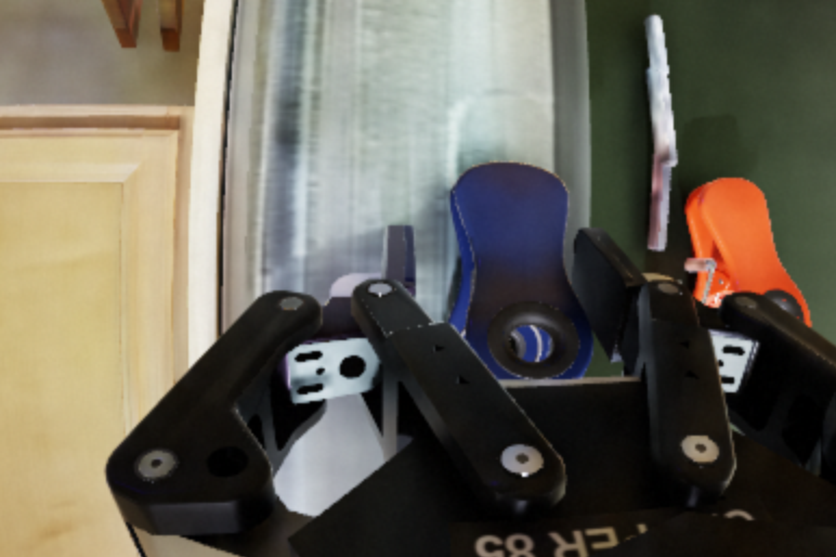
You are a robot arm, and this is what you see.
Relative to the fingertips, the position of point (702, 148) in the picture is higher.
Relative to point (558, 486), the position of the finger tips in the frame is higher.
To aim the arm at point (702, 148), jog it 9.1 cm to the right and 2.2 cm up.
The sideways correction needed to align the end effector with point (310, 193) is 5.2 cm to the left.
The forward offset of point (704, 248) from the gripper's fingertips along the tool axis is 2.4 cm.
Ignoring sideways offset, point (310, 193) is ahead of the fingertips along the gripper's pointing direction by 0.6 cm.
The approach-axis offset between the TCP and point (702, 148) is 5.2 cm.
